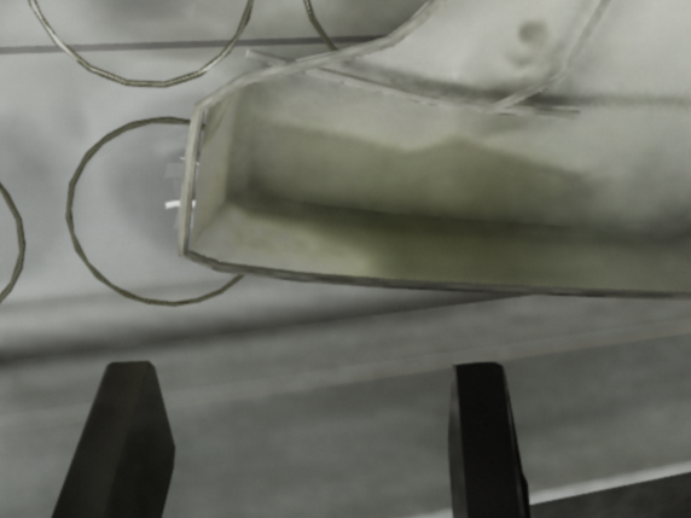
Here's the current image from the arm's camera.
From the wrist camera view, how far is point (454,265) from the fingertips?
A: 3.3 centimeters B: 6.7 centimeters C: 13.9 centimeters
B
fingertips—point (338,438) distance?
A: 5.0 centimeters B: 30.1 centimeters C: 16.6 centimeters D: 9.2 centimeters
A
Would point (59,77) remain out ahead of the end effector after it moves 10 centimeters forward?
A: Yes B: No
B
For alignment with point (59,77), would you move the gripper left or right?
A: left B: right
A
